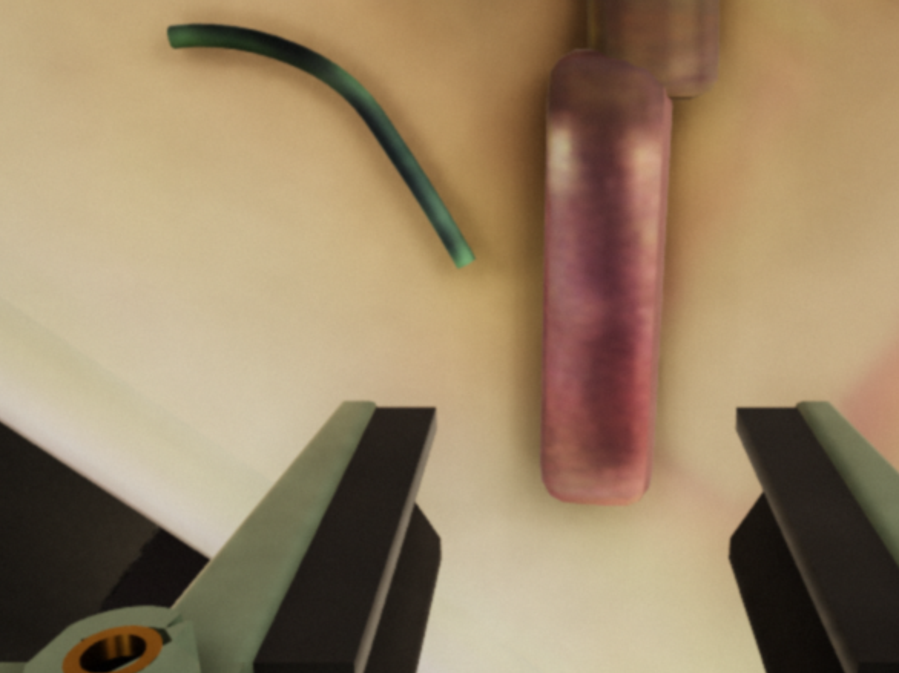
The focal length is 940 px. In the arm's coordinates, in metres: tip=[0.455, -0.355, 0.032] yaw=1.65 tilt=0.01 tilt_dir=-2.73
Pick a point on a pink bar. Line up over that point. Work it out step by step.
Pink bar: pixel (582, 448)
Going straight down, the gripper lands at: (580, 404)
Gap right in the image ≈ 0.000 m
Gap up in the image ≈ -0.008 m
Image right, in the arm's axes = (cos(yaw), sin(yaw)) = (cos(1.65), sin(1.65)) = (-0.079, 0.997)
Image up, in the arm's axes = (-sin(yaw), cos(yaw)) = (-0.997, -0.079)
Move = gap right × image right + gap up × image up = 0.000 × (-0.079, 0.997) + (-0.008) × (-0.997, -0.079) = (0.008, 0.001) m
Goal = tip + move = (0.455, -0.355) + (0.008, 0.001) = (0.463, -0.354) m
Distance to move = √(0.008² + 0.001²) = 0.008 m
Lined up to begin with (within 0.02 m)? 0.008 < 0.02, so yes
